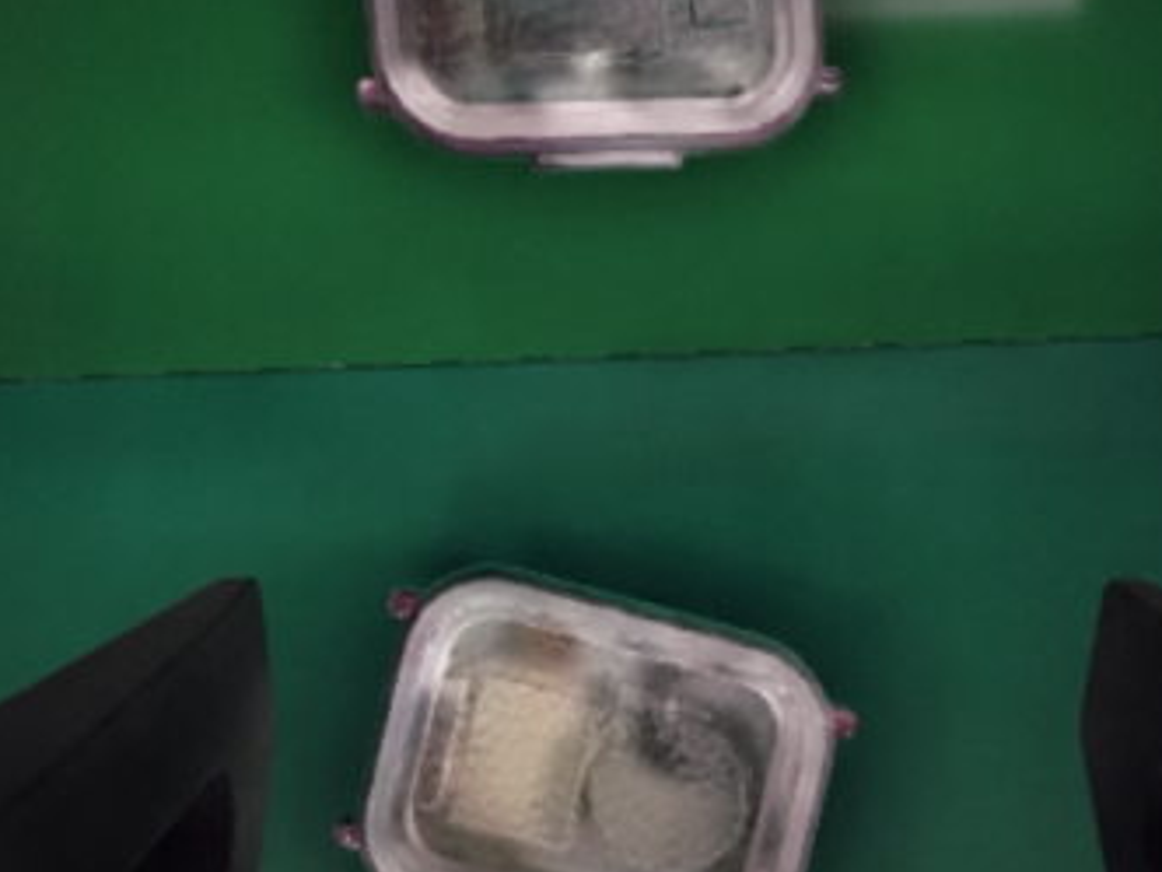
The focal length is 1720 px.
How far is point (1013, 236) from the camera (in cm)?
18.8
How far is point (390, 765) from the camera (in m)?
0.174
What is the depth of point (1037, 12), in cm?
18.7
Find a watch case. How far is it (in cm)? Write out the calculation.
Pixel: (551, 786)
Edge pixels: (375, 725), (814, 835)
Apparent size = √((814 - 375)² + (835 - 725)²) = 453 px
True size ≈ 4.6 cm
Depth = focal length × true size / apparent size = 1720 × 4.6 / 453 = 17.5 cm
